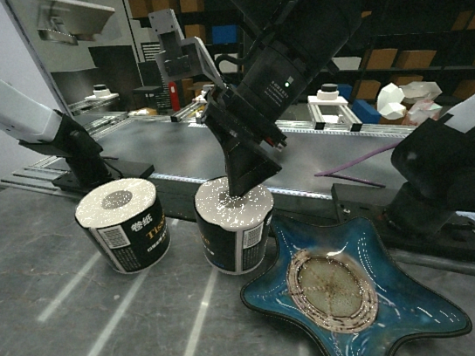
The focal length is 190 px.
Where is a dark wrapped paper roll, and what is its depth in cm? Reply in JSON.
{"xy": [241, 250], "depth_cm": 22.9}
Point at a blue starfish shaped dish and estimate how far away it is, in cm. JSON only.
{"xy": [360, 326], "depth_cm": 20.6}
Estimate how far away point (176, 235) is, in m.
0.33
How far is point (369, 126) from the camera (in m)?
0.68
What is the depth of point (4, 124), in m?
0.27
